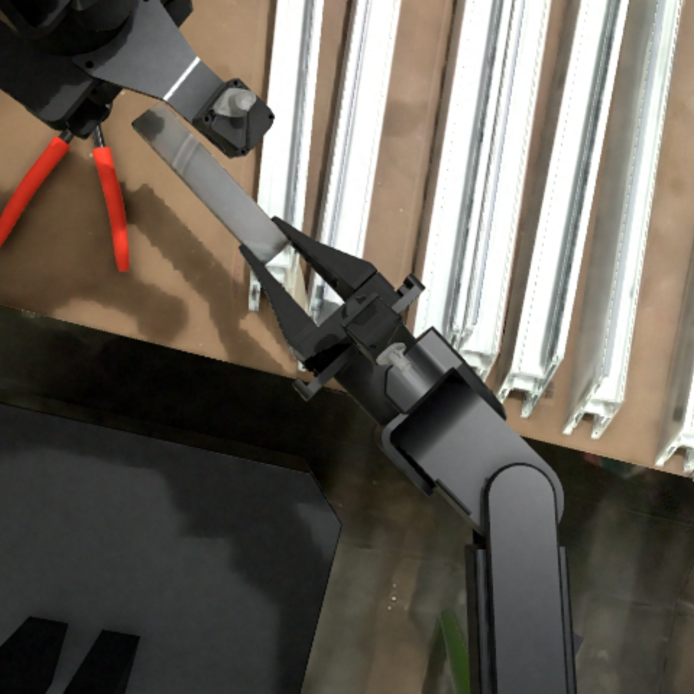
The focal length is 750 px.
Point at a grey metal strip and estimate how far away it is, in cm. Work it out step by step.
Position in the image: (259, 239)
Edges: (144, 111), (277, 255)
Apparent size = √((277 − 144)² + (255 − 111)²) = 196 px
Physical size ≈ 12.1 cm
Distance = focal length × physical size ÷ apparent size = 750 × 12.1 ÷ 196 = 46.3 cm
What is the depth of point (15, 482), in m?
0.995
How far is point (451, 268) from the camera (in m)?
0.592
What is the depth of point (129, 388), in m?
1.271
